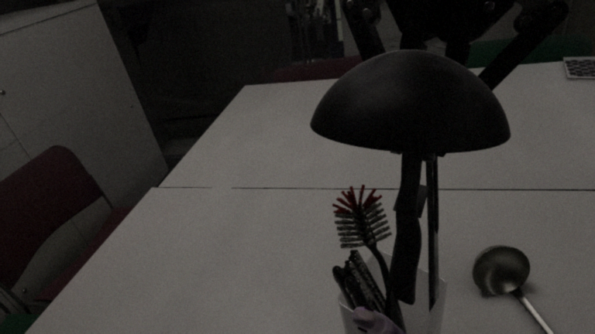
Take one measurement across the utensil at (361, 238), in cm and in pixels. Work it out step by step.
Real size ≈ 7.2 cm
Opposite edges: (340, 244), (391, 232)
Apparent size = √((391 − 340)² + (244 − 232)²) = 52 px
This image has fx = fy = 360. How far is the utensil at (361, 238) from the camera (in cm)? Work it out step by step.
Distance from the camera = focal length × real size ÷ apparent size = 360 × 7.2 ÷ 52 = 49.8 cm
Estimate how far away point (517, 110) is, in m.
1.073
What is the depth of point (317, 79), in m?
1.694
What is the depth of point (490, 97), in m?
0.154
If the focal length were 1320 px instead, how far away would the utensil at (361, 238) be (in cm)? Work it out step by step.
Distance from the camera = focal length × real size ÷ apparent size = 1320 × 7.2 ÷ 52 = 182.8 cm
